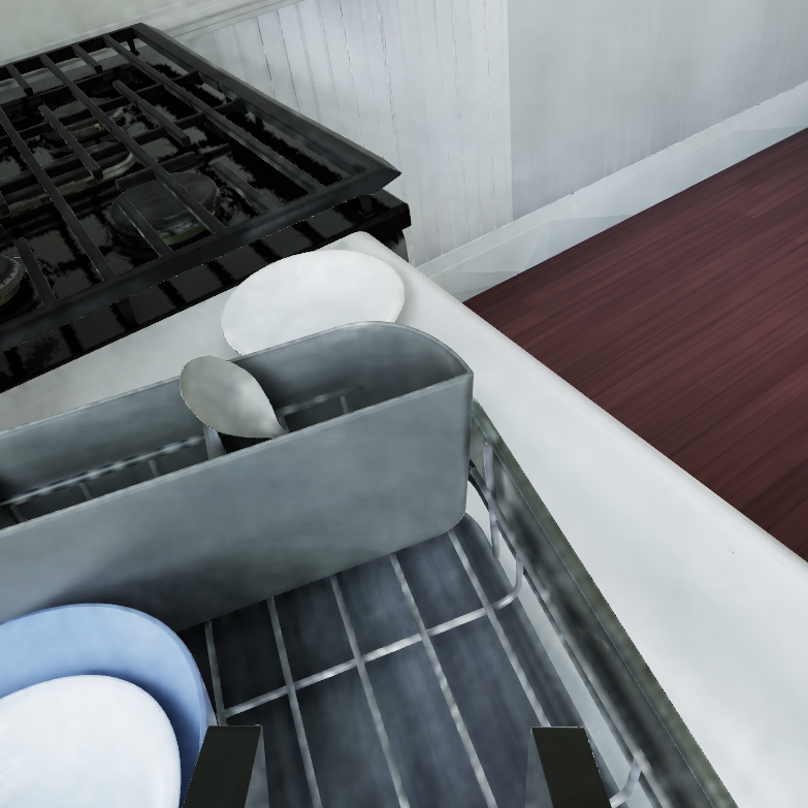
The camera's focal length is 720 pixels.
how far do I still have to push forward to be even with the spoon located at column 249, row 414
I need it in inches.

Approx. 8.1 in

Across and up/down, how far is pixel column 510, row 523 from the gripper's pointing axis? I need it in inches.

2.2 in right and 3.5 in down

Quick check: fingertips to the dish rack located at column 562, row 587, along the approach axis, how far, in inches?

Approx. 6.4 in

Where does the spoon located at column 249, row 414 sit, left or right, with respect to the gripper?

Left

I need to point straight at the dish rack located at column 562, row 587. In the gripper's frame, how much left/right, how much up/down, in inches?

2.7 in right and 3.5 in down

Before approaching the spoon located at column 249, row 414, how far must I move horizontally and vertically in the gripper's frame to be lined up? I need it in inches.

2.3 in left and 1.3 in down

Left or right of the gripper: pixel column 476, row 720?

Right

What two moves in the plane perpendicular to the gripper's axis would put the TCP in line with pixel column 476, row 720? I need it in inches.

1.5 in right and 6.4 in down

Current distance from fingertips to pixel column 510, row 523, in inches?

Approx. 9.2 in

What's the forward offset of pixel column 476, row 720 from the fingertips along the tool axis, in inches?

Approx. 6.8 in

